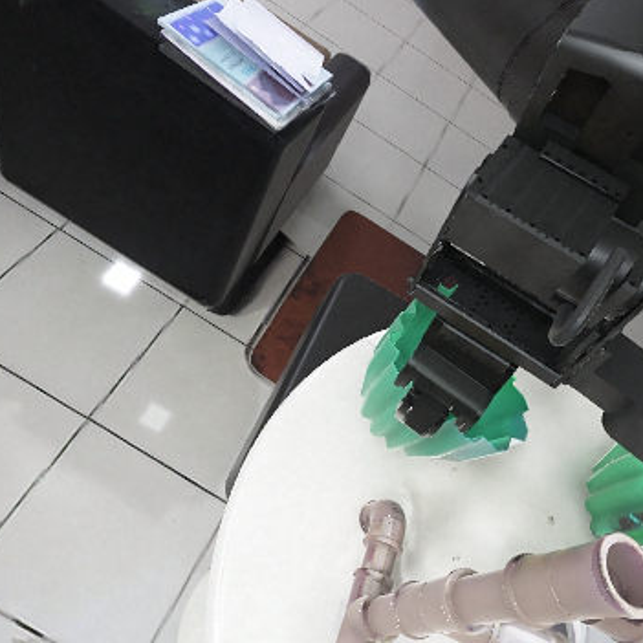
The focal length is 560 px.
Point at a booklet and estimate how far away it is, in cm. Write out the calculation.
Pixel: (189, 66)
Edge pixels: (160, 44), (277, 131)
Span in the image = √((277 − 160)² + (131 − 44)²) = 146 px
Actual span ≈ 26.4 cm
Distance = focal length × actual span ÷ span in the image = 560 × 26.4 ÷ 146 = 101.3 cm
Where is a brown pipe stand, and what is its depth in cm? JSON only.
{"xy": [526, 607], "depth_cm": 26.3}
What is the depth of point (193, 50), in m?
1.015
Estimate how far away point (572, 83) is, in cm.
24.1
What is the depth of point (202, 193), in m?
1.222
